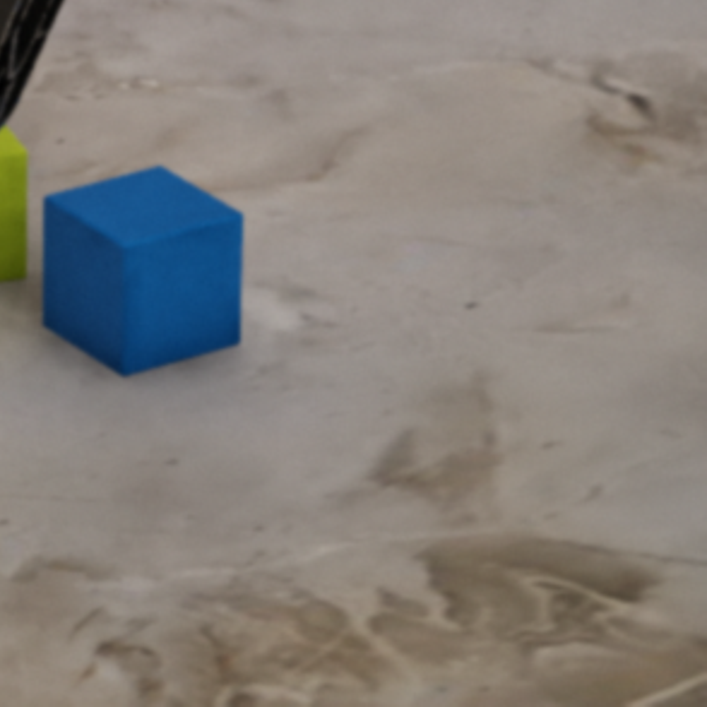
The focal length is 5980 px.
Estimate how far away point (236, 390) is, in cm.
119.8
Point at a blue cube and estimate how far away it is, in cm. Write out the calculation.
Pixel: (128, 296)
Endpoints: (43, 271), (242, 271)
Size in pixels = 242 - 43 = 199 px
True size ≈ 4.1 cm
Distance from the camera = focal length * true size / size in pixels = 5980 * 4.1 / 199 = 123.2 cm
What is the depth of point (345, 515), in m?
1.147
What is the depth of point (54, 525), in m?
1.144
